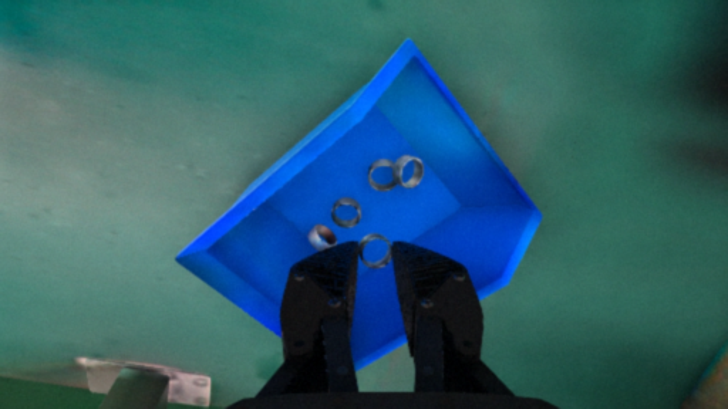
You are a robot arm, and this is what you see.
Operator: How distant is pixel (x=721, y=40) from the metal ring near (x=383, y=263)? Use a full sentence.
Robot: The metal ring near (x=383, y=263) and pixel (x=721, y=40) are 0.209 meters apart.
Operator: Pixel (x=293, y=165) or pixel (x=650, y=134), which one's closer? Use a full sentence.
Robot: Of pixel (x=293, y=165) and pixel (x=650, y=134), the one nearer the lens is pixel (x=293, y=165).
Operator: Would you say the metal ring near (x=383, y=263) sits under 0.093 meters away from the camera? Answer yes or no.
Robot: no
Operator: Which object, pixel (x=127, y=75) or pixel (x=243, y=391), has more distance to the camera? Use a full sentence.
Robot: For pixel (x=127, y=75) versus pixel (x=243, y=391), the deeper object is pixel (x=243, y=391).
